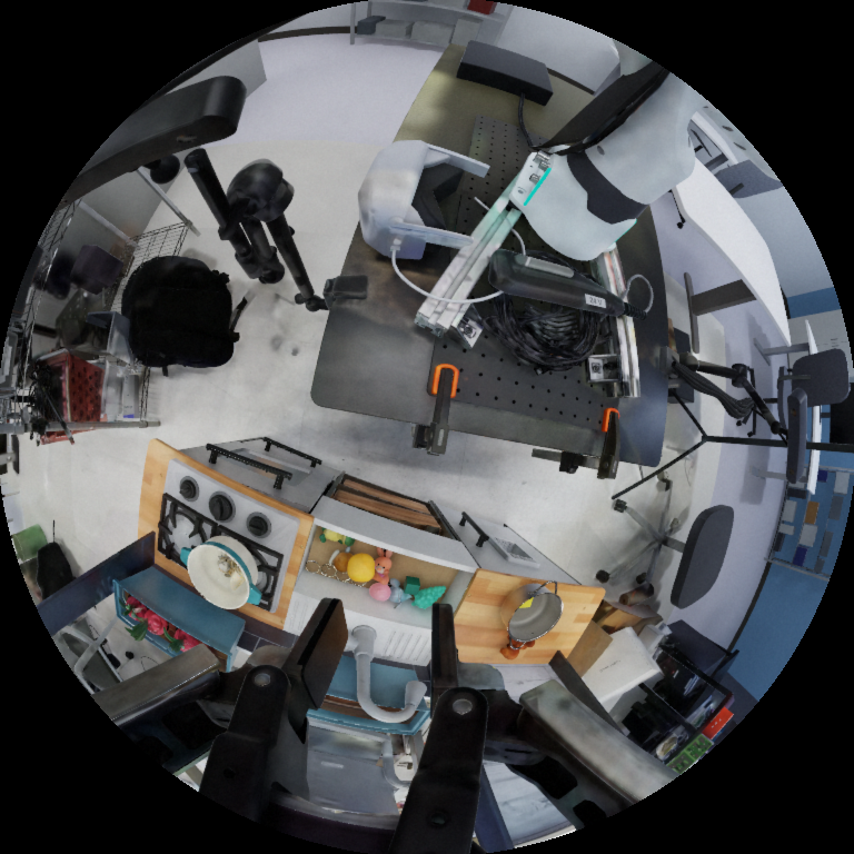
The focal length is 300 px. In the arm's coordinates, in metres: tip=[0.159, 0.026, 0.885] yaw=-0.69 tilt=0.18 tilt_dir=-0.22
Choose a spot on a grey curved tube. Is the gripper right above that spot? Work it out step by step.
Grey curved tube: pixel (413, 697)
Going straight down, the gripper lands at: (379, 440)
Offset right in the image ≈ 0.031 m
Offset up in the image ≈ -0.377 m
Image right, in the arm's axes = (cos(yaw), sin(yaw)) = (cos(-0.69), sin(-0.69)) = (0.771, -0.637)
Image up, in the arm's axes = (-sin(yaw), cos(yaw)) = (0.637, 0.771)
Move = offset right * image right + offset up * image up = 0.031 * (0.771, -0.637) + (-0.377) * (0.637, 0.771) = (-0.216, -0.310) m
New position = tip + move = (0.159, 0.026) + (-0.216, -0.310) = (-0.057, -0.284) m
Length of the move = sqrt((-0.216)^2 + (-0.310)^2) = 0.378 m
Lined up (within 0.02 m)? 0.378 >= 0.02, so no
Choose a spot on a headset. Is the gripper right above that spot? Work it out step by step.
Headset: pixel (403, 201)
Going straight down, the gripper lands at: (379, 440)
Offset right in the image ≈ 0.017 m
Offset up in the image ≈ 0.321 m
Image right, in the arm's axes = (cos(yaw), sin(yaw)) = (cos(-0.69), sin(-0.69)) = (0.771, -0.637)
Image up, in the arm's axes = (-sin(yaw), cos(yaw)) = (0.637, 0.771)
Move = offset right * image right + offset up * image up = 0.017 * (0.771, -0.637) + 0.321 * (0.637, 0.771) = (0.218, 0.237) m
New position = tip + move = (0.159, 0.026) + (0.218, 0.237) = (0.377, 0.263) m
Length of the move = sqrt(0.218^2 + 0.237^2) = 0.322 m
Lined up (within 0.02 m)? 0.322 >= 0.02, so no
